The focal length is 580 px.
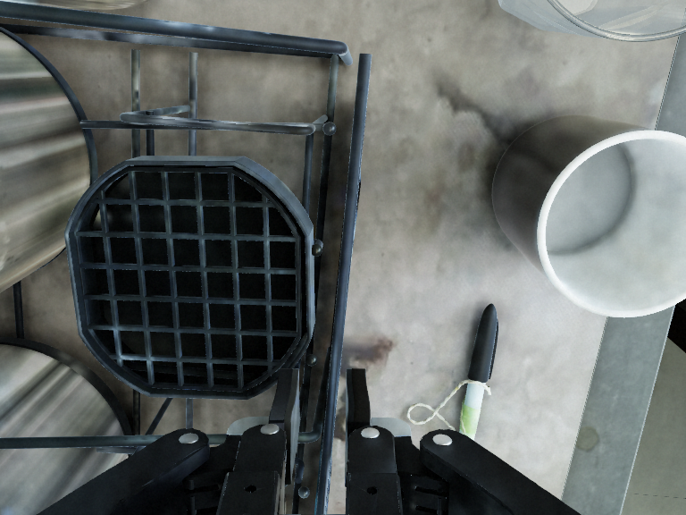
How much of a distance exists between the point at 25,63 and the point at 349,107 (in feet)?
0.551

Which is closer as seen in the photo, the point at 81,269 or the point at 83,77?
the point at 81,269

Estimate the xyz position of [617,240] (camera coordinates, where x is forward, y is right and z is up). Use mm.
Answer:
(329, 155, 10)

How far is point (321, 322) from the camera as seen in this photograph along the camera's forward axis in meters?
0.372

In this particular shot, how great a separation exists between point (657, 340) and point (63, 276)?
379mm

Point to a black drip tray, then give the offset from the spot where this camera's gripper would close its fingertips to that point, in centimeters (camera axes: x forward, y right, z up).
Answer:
(117, 358), offset (6.2, -9.5, 0.1)

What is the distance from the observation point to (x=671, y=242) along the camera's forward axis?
28.4cm

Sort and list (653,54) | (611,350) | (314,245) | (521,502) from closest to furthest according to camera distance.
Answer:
(521,502) → (314,245) → (653,54) → (611,350)

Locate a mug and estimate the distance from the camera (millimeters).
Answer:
(623,188), 333 millimeters

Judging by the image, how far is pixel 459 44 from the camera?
1.050 ft

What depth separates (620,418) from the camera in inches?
15.29

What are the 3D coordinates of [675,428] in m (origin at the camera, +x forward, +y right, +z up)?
(1.350, 0.771, -0.396)

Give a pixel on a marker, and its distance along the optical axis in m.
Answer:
(472,401), 0.372 m

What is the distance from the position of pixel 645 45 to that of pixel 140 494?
0.327 metres

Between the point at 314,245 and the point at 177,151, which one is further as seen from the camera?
the point at 177,151

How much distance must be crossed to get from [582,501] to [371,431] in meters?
0.325

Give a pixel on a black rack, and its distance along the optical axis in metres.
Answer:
(221, 43), 0.315 metres

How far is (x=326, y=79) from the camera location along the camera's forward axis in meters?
0.328

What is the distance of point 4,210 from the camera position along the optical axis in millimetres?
248

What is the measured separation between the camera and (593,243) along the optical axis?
0.342m

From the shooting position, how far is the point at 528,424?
38.8 centimetres
